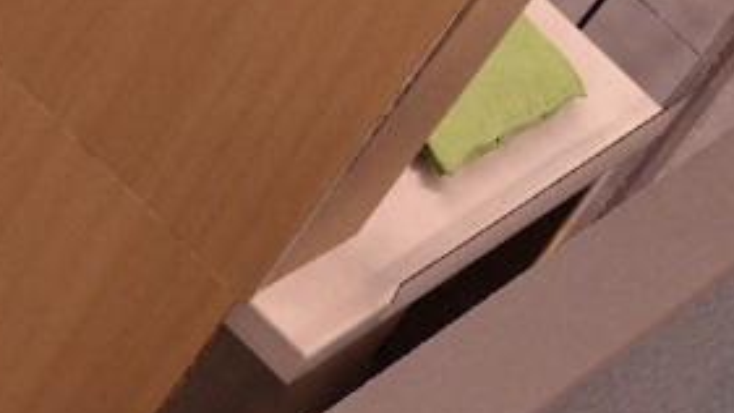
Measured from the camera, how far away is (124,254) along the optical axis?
267.6 cm

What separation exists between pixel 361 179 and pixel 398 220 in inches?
3.60

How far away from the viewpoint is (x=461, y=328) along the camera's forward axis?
7.626 feet

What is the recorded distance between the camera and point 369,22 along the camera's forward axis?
2568mm

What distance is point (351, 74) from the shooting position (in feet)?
8.470

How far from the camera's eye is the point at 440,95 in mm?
2632

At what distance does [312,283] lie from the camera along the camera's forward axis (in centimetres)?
267.9

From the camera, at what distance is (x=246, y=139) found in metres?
2.621

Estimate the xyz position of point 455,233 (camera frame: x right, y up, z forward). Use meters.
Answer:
(0.036, -0.011, 2.743)

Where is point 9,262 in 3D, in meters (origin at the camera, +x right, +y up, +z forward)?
(-0.143, -0.022, 2.710)

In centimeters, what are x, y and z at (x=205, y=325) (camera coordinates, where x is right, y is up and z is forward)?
(-6.4, -4.7, 266.6)

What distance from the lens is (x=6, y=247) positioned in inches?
106.60

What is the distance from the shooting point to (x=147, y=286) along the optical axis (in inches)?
105.32

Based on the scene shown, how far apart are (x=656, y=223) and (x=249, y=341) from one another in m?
0.291
